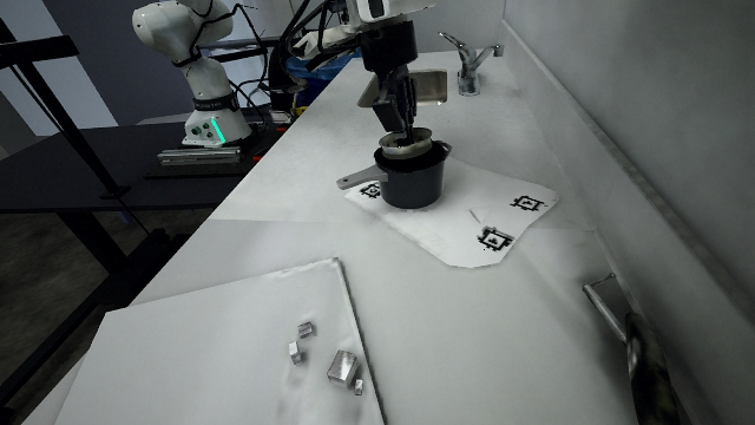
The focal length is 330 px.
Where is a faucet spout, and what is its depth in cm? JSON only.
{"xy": [488, 50], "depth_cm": 83.4}
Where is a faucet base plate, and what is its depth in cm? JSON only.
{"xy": [472, 90], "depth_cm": 93.2}
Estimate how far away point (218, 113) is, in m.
1.007
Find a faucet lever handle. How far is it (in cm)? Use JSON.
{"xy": [470, 54], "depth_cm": 95.6}
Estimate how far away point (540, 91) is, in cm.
72.9
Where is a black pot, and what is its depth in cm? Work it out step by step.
Pixel: (401, 178)
Edge pixels: (337, 185), (444, 172)
Apparent size = sqrt((444 - 337)^2 + (185 - 172)^2) = 108 px
Actual size ≈ 16.8 cm
Distance = focal length * actual size / apparent size = 330 * 16.8 / 108 = 51.3 cm
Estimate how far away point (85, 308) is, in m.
1.456
